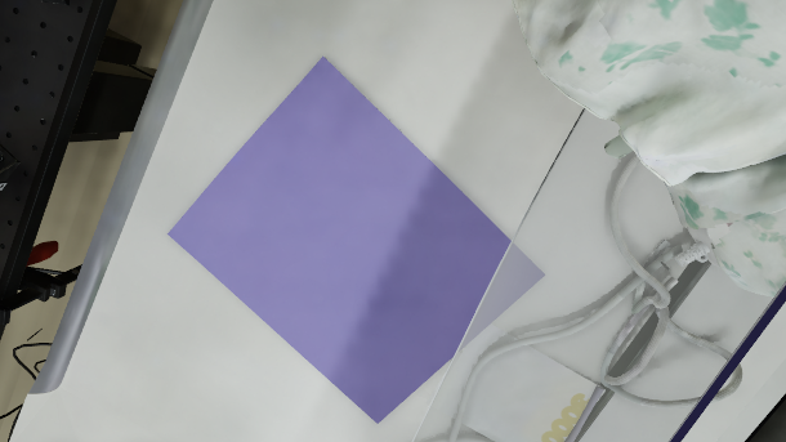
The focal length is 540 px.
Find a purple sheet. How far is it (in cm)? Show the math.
Pixel: (384, 290)
Opposite edges: (244, 144), (461, 340)
Size in the image = sqrt((461 - 244)^2 + (340 - 144)^2) = 292 px
Actual size: about 31.9 cm
Distance from the camera = focal length * actual size / size in the image = 540 * 31.9 / 292 = 59.0 cm
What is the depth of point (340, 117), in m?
0.561
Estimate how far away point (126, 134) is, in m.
1.329
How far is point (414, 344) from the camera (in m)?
0.614
